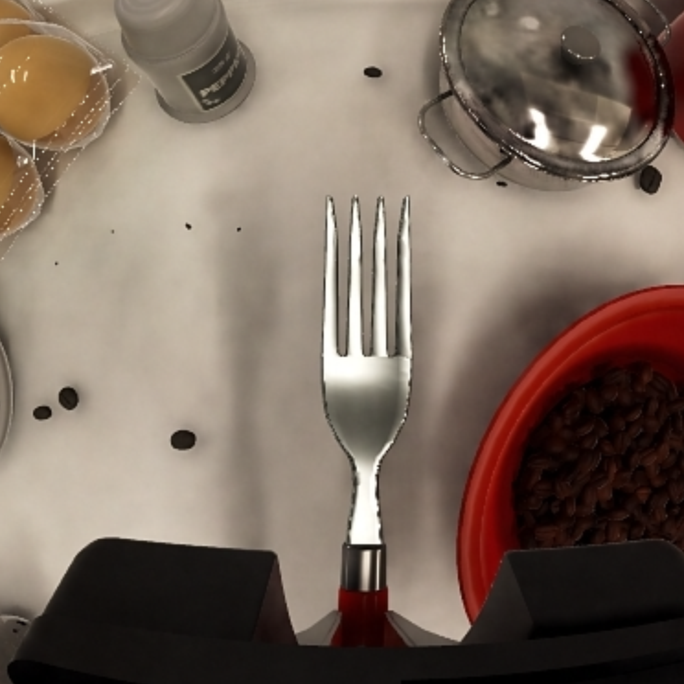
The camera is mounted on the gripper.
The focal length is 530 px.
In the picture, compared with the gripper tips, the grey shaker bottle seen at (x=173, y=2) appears higher.
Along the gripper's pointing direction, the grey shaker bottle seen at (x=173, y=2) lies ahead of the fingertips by 6 centimetres.
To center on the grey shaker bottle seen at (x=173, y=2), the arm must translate left.
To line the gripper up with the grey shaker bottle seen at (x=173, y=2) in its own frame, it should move 6 centimetres to the left and 18 centimetres up.
